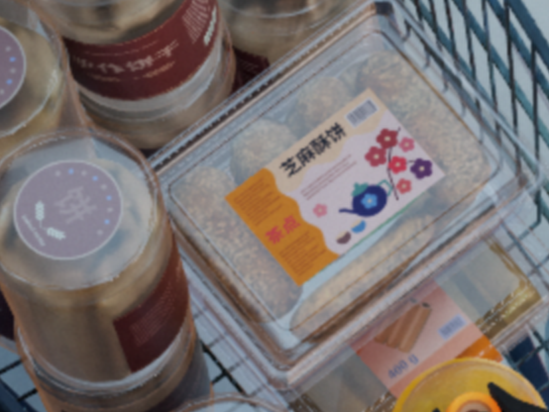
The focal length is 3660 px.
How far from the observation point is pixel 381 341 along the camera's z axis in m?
2.42

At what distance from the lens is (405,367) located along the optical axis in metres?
2.41

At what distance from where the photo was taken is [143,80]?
2.35 m

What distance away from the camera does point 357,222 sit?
7.694 feet

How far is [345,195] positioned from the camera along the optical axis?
2353 millimetres

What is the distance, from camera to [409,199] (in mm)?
2347

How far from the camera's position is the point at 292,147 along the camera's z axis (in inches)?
93.29

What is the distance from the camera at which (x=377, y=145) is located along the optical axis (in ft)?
7.75

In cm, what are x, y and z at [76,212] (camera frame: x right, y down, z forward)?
(-11.9, 0.4, 220.4)

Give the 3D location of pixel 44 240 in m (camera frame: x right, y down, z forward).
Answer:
(-0.138, 0.021, 2.198)

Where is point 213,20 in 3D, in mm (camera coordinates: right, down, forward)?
(-40, -120, 2370)

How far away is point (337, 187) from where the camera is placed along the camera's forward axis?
7.729 feet
